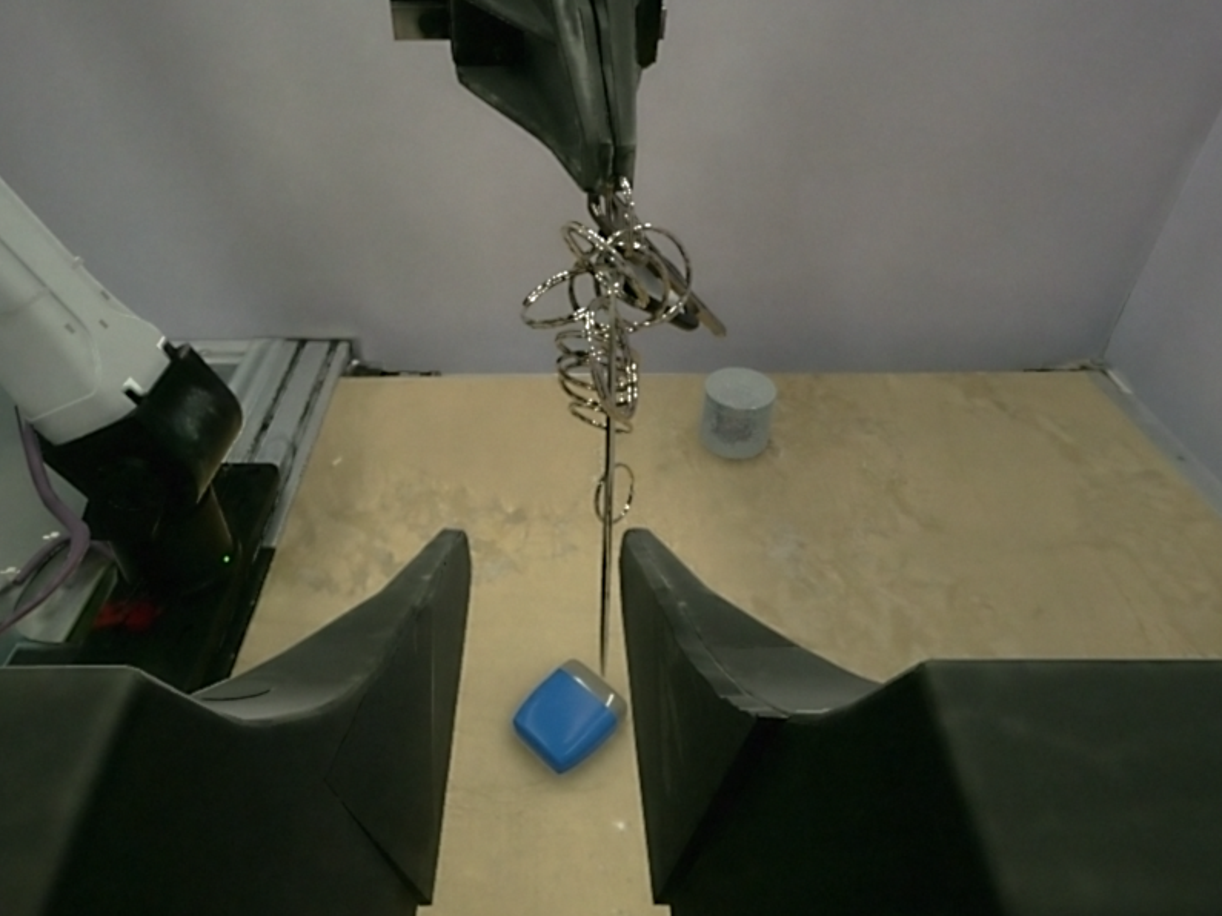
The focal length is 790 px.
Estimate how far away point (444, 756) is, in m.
0.126
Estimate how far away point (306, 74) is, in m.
0.616
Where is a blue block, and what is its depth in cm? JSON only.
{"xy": [563, 716], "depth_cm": 43.2}
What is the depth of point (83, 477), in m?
0.415
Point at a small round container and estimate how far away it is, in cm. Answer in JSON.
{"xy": [713, 426], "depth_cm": 63.1}
